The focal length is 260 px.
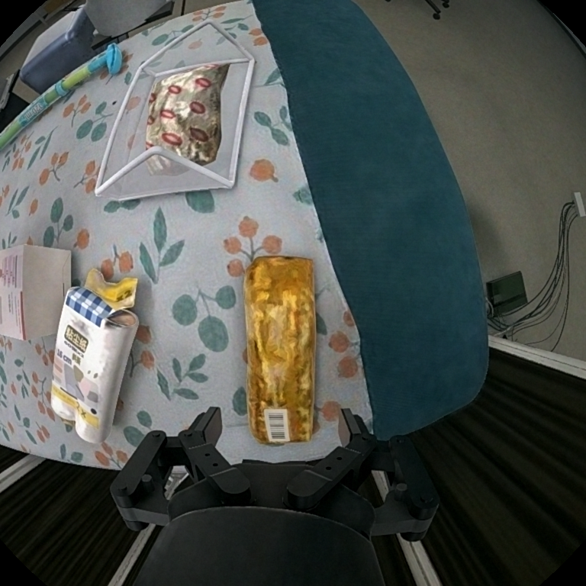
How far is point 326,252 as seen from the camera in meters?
0.255

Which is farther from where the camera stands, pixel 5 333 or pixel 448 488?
pixel 448 488

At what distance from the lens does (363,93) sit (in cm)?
24.9

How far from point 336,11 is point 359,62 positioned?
14.6cm

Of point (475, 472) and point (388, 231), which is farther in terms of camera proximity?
point (475, 472)

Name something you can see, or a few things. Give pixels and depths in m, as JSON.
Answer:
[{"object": "golden yellow package", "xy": [272, 327], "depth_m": 0.228}, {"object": "pale gold package", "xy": [197, 104], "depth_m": 0.216}]

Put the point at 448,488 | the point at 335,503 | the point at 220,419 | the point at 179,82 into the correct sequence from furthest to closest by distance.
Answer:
the point at 448,488, the point at 179,82, the point at 220,419, the point at 335,503

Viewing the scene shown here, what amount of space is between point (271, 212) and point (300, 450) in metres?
0.260

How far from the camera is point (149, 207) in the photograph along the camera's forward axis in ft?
0.828

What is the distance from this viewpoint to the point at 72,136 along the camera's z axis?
24.7 cm

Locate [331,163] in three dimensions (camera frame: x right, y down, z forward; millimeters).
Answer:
(41, -136, 253)

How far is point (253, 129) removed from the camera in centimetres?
25.0

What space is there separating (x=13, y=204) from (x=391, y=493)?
60.0 centimetres

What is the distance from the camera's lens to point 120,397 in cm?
25.9

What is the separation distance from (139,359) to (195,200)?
18.7 centimetres

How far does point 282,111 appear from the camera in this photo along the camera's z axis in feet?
0.818

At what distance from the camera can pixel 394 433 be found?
0.862ft

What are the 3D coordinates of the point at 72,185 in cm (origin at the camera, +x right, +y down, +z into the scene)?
(-30.3, -14.8, 25.0)
